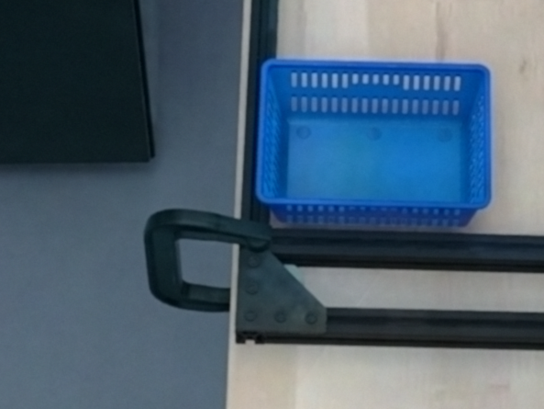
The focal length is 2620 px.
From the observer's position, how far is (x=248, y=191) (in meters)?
1.78

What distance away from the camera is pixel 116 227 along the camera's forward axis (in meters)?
2.75

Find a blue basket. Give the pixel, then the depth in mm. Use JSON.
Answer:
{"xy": [326, 174], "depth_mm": 1804}

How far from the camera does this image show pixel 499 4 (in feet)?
6.15

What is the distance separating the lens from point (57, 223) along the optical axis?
2756mm

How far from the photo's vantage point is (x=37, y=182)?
2781 millimetres

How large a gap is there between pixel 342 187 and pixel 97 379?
916 millimetres

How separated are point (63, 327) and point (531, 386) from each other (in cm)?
104.4

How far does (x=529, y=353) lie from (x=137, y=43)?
912 millimetres

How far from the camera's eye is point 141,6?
2.54 m

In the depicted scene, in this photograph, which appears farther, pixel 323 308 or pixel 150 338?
pixel 150 338

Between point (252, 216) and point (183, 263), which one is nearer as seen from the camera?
point (252, 216)

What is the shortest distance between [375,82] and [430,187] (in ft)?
0.31

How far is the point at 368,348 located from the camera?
1.74 metres

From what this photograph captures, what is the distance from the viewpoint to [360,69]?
5.859 feet

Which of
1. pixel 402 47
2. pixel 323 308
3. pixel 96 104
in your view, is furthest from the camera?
pixel 96 104

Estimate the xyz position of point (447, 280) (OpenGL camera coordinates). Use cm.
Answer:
(11.8, -5.1, -176.5)

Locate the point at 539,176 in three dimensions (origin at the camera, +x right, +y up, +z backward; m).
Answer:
(0.185, 0.020, -1.804)
